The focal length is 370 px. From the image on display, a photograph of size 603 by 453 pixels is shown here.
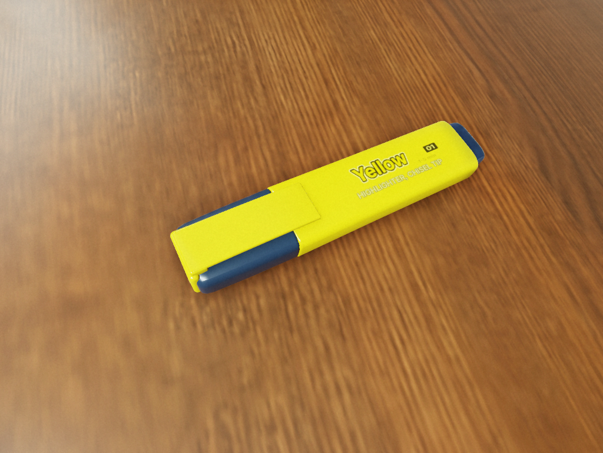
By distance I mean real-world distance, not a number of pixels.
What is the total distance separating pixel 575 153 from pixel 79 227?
0.196 meters

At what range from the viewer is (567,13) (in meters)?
0.207

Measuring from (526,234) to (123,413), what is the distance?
0.476 feet

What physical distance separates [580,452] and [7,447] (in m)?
0.156

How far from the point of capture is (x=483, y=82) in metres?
0.174

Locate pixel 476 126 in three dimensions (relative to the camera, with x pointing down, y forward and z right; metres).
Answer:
(-0.043, 0.161, 0.075)

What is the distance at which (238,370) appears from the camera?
10.8 cm

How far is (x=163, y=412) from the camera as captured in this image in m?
0.101

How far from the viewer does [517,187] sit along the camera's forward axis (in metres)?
0.149

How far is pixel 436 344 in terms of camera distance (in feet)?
0.385

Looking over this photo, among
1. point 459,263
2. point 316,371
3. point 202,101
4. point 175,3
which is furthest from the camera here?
point 175,3

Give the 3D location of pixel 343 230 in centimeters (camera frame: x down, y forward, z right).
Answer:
(0.1, 12.2, 1.4)

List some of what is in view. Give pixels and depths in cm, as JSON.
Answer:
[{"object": "yellow highlighter", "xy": [357, 205], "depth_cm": 12.1}]

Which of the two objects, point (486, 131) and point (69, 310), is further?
point (486, 131)

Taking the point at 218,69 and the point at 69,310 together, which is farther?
the point at 218,69

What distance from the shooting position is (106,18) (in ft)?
0.547

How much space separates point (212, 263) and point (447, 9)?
18.6cm

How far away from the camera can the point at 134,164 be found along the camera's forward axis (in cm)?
13.5
